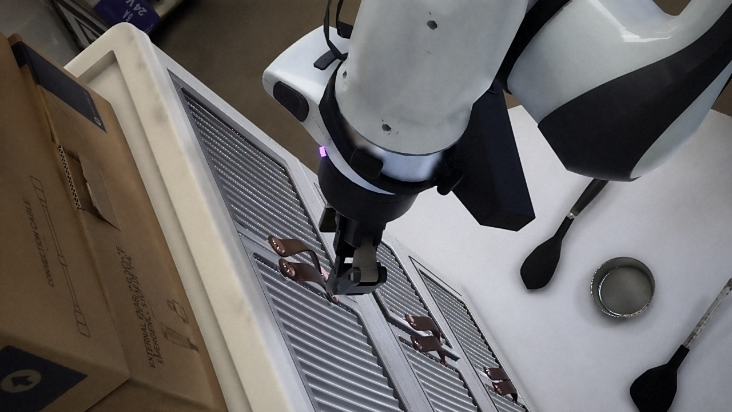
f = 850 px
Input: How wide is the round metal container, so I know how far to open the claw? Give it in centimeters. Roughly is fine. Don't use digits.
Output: nine centimetres
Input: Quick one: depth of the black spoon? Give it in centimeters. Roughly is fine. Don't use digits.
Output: one hundred thirty-four centimetres
